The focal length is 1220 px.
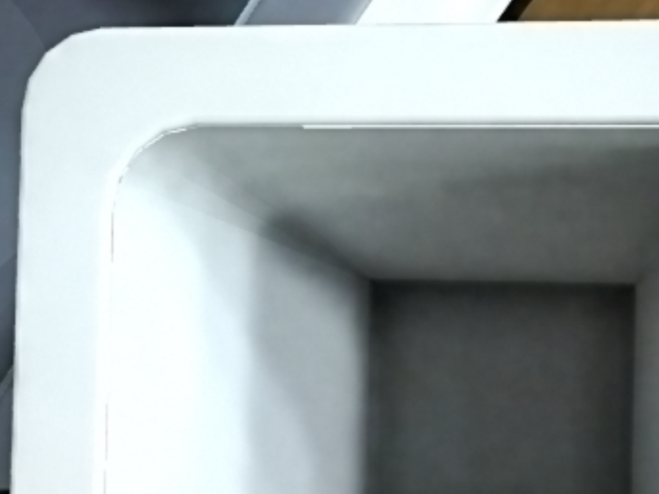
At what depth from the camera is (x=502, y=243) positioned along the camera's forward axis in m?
0.101

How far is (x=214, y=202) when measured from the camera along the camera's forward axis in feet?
0.278

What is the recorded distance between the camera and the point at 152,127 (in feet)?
0.238

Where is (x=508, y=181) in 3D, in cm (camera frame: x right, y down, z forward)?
(1.2, -0.4, 8.1)

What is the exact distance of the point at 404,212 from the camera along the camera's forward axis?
0.092 m

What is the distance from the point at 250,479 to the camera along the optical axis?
0.306 feet

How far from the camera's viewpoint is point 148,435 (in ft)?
0.254

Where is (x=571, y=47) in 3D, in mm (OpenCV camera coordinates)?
(14, -11, 68)

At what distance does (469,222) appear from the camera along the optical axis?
0.094m

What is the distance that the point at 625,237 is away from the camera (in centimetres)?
9.6

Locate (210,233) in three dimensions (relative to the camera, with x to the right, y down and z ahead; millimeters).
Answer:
(-8, -1, 86)

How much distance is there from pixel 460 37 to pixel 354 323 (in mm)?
52

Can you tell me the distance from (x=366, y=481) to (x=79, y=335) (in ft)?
0.180

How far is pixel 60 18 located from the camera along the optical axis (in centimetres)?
27.4

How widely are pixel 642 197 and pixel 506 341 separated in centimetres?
3.9

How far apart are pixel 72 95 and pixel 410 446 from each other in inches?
2.37
